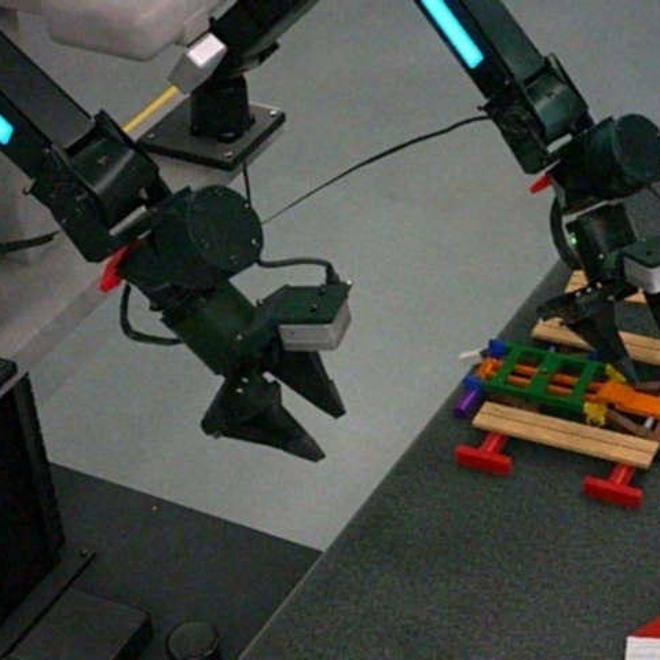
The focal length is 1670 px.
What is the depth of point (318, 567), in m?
1.397
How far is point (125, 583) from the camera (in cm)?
210.6
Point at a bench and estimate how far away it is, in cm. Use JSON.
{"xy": [607, 439], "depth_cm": 146.2}
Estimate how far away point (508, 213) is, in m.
3.263
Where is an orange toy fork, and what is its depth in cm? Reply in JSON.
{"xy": [642, 407], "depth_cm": 150.5}
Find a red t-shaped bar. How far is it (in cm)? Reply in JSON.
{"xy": [465, 457], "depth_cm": 147.0}
